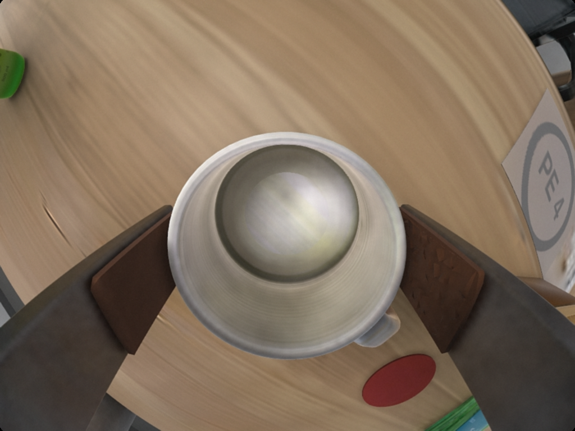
The estimated depth of the red round coaster @ (400, 379) from the camera is 8 inches.
The camera's distance to point (395, 253) comes out to 3 inches.
For point (281, 274) versus point (267, 143), closer to the camera is point (267, 143).
